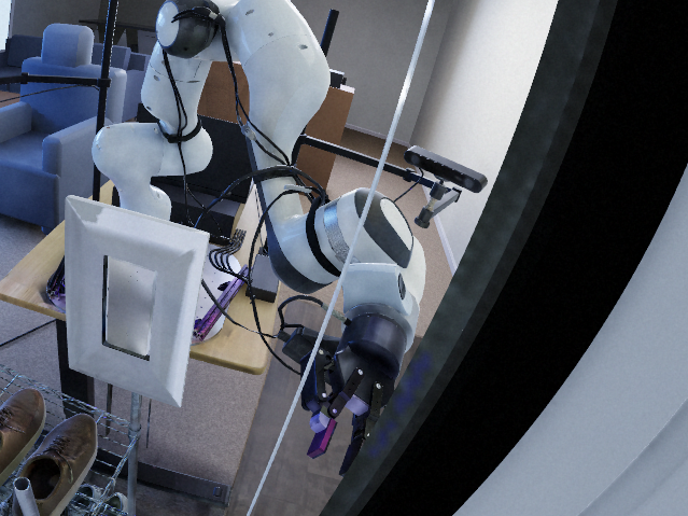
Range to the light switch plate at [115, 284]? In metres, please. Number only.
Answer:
0.235
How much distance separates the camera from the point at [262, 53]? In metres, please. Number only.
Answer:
0.552
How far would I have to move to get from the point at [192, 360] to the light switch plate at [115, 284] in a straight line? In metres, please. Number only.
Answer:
1.809
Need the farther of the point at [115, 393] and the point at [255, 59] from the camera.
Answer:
point at [115, 393]
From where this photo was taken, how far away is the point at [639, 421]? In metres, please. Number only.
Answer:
0.193
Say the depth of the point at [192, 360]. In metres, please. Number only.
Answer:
1.912
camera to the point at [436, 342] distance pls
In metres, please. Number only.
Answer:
0.207
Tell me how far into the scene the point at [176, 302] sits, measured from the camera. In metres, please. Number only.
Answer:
0.234
